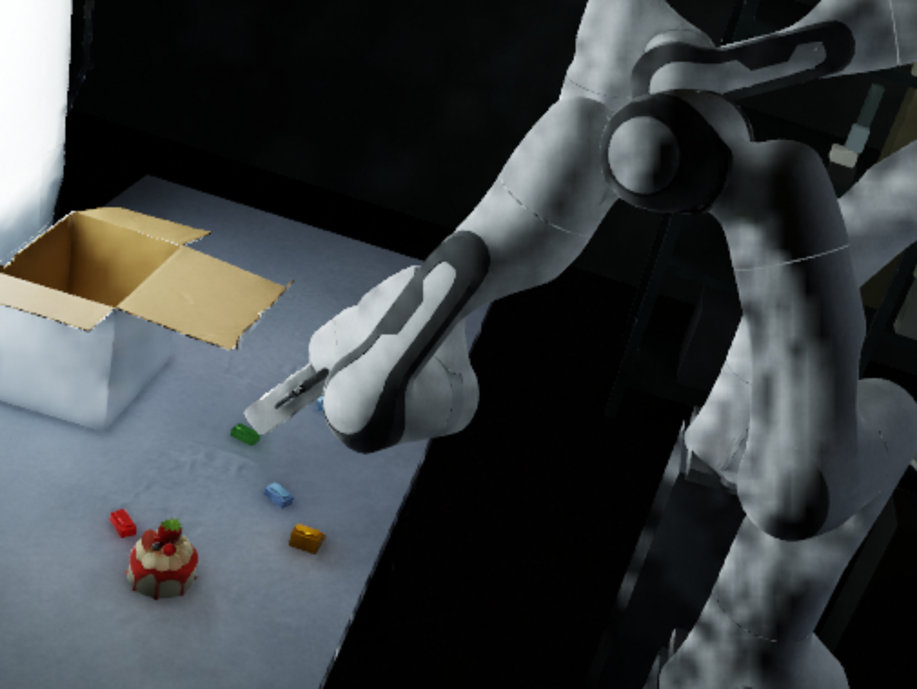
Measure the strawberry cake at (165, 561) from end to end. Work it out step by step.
Real span ≈ 6.9 cm
Opposite edges: (129, 581), (193, 547)
Apparent span = √((193 − 129)² + (581 − 547)²) = 72 px
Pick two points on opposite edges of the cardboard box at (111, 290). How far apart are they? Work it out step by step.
Real span ≈ 21.6 cm
Opposite edges: (67, 216), (159, 370)
Apparent span = √((159 − 67)² + (370 − 216)²) = 179 px
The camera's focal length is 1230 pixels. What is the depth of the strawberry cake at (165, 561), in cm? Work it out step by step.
Distance from the camera = focal length × real span ÷ apparent span = 1230 × 6.9 ÷ 72 = 117.9 cm
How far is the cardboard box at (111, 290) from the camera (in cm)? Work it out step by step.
Distance from the camera = focal length × real span ÷ apparent span = 1230 × 21.6 ÷ 179 = 148.4 cm
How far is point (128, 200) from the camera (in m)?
1.905
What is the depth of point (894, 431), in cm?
116.3
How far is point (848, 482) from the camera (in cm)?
108.4
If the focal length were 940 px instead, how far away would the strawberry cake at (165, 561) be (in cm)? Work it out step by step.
Distance from the camera = focal length × real span ÷ apparent span = 940 × 6.9 ÷ 72 = 90.1 cm
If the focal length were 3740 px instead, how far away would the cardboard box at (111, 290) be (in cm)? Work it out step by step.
Distance from the camera = focal length × real span ÷ apparent span = 3740 × 21.6 ÷ 179 = 451.3 cm
